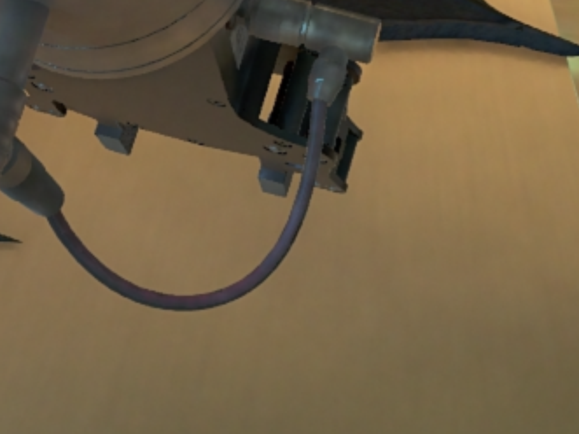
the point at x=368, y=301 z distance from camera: 48.7 centimeters
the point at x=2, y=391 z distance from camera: 43.0 centimeters
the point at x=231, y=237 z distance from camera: 51.6 centimeters
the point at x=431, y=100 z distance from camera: 62.9 centimeters
